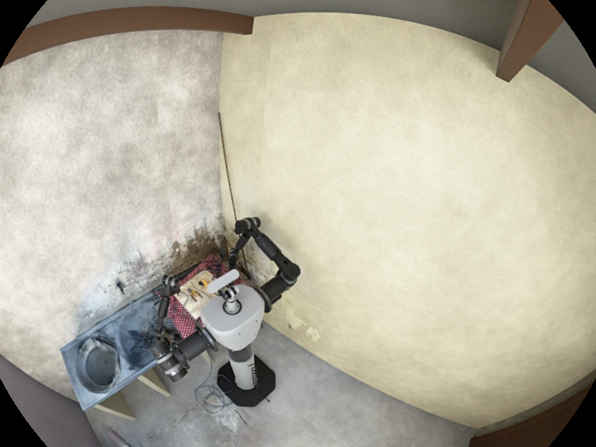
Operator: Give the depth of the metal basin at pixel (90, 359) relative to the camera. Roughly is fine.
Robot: The camera is 98 centimeters from the metal basin at pixel (90, 359).
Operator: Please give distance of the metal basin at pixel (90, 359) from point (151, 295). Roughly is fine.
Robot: Around 77 centimeters, point to point.
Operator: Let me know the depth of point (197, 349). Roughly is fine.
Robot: That's 86 centimeters.
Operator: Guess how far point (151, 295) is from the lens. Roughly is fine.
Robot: Roughly 151 centimeters from the viewpoint.
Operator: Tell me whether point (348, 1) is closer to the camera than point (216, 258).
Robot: yes
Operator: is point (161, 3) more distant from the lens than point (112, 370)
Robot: no
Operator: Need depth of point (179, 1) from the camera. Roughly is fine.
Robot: Roughly 54 centimeters.
